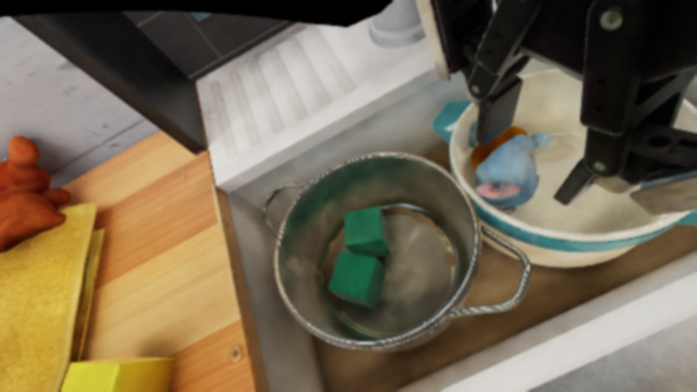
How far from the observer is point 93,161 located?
23.1cm

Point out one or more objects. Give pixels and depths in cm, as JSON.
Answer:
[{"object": "green block", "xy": [370, 227], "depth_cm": 21.4}, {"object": "silver pot", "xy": [433, 301], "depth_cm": 20.1}, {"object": "green cube", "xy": [362, 281], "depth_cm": 19.4}]

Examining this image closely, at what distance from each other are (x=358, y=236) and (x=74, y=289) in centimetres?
17.9

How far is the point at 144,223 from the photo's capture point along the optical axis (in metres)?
0.192

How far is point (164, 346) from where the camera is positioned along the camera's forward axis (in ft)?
0.492

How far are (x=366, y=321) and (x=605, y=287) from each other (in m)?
0.151

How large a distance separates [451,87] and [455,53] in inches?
3.37

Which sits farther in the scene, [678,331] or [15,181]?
[678,331]

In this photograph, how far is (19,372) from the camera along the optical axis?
0.154 m

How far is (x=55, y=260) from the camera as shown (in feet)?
0.583

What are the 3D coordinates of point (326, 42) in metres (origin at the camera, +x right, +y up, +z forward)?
(-0.017, 0.117, 0.216)

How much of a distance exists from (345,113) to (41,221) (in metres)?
0.212

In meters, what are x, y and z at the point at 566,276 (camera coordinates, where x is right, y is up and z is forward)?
(0.141, -0.052, 0.183)

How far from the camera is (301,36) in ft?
0.747

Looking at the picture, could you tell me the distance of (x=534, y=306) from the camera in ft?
0.594

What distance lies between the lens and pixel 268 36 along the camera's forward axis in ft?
0.775

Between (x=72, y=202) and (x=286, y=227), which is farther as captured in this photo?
(x=72, y=202)

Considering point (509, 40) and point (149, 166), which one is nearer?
point (509, 40)
